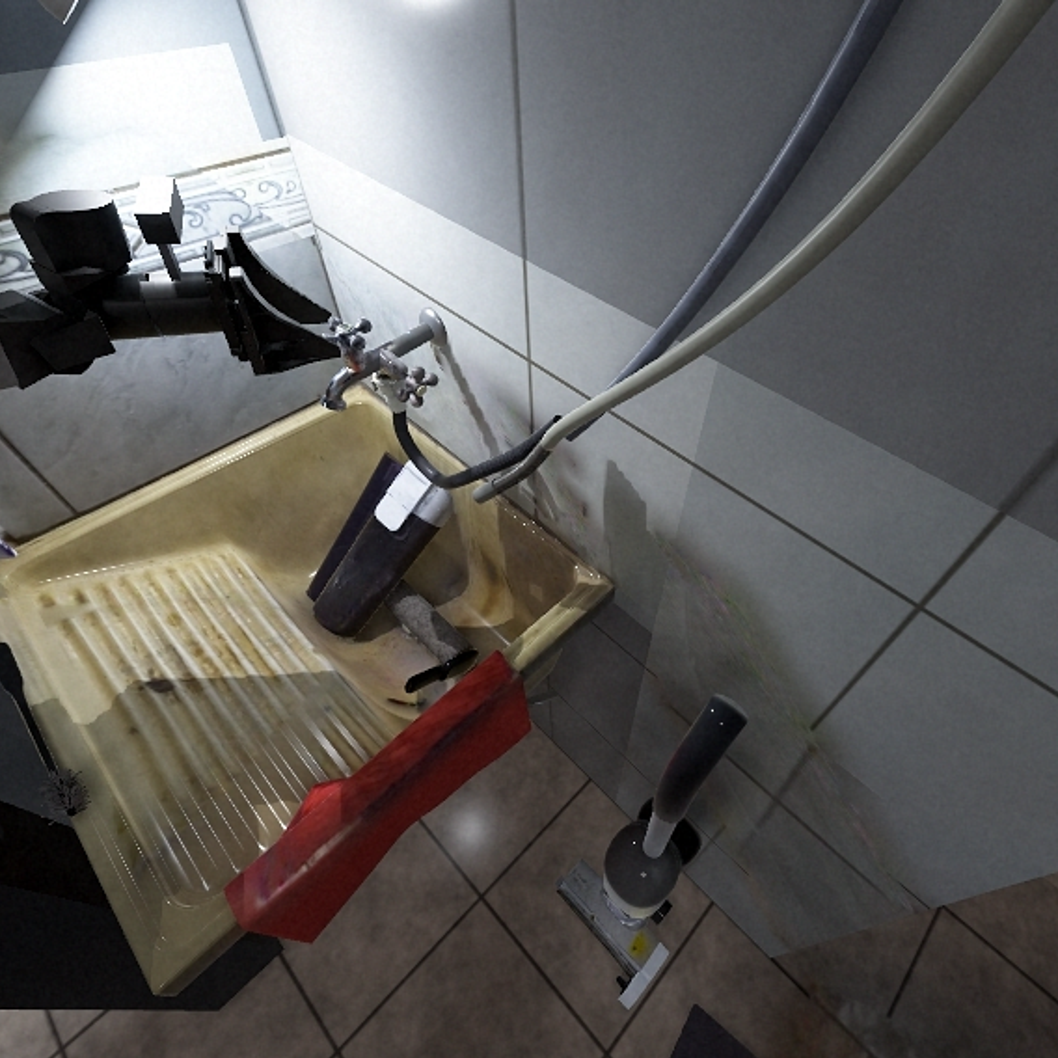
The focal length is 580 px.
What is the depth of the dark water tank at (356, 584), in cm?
98.0
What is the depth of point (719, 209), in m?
0.382
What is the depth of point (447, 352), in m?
0.744
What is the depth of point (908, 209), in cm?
30.9
